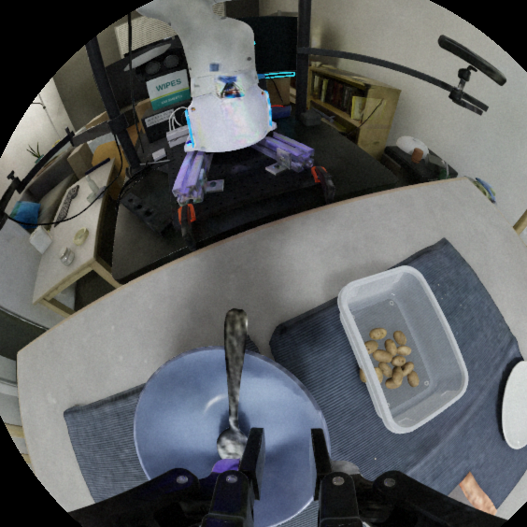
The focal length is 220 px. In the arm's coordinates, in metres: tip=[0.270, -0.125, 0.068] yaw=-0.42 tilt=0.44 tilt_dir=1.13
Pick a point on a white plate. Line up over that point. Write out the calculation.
White plate: at (515, 394)
Spot straight below the gripper: (287, 421)
Offset right in the picture ≈ 0.337 m
Offset up in the picture ≈ -0.033 m (measured parallel to the ground, though from here the point appears above the landing spot)
Picture right, in the arm's axes = (cos(yaw), sin(yaw)) = (cos(-0.42), sin(-0.42)) = (0.913, -0.408)
Picture up, in the arm's axes = (-sin(yaw), cos(yaw)) = (0.408, 0.913)
Move = offset right × picture right + offset up × picture up = 0.337 × (0.913, -0.408) + (-0.033) × (0.408, 0.913) = (0.294, -0.168) m
Goal = tip + move = (0.270, -0.125) + (0.294, -0.168) = (0.564, -0.293) m
Length of the move = √(0.294² + (-0.168)²) = 0.339 m
Lined up before moving (within 0.02 m)? 0.339 ≥ 0.02, so no
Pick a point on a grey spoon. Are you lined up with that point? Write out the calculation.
Grey spoon: at (233, 329)
Spot straight below the gripper: (287, 421)
Offset right in the picture ≈ -0.038 m
Offset up in the picture ≈ 0.070 m
Picture right, in the arm's axes = (cos(yaw), sin(yaw)) = (cos(-0.42), sin(-0.42)) = (0.913, -0.408)
Picture up, in the arm's axes = (-sin(yaw), cos(yaw)) = (0.408, 0.913)
Move = offset right × picture right + offset up × picture up = -0.038 × (0.913, -0.408) + 0.070 × (0.408, 0.913) = (-0.006, 0.079) m
Goal = tip + move = (0.270, -0.125) + (-0.006, 0.079) = (0.264, -0.046) m
Length of the move = √((-0.006)² + 0.079²) = 0.079 m
Lined up (within 0.02 m)? 0.079 ≥ 0.02, so no
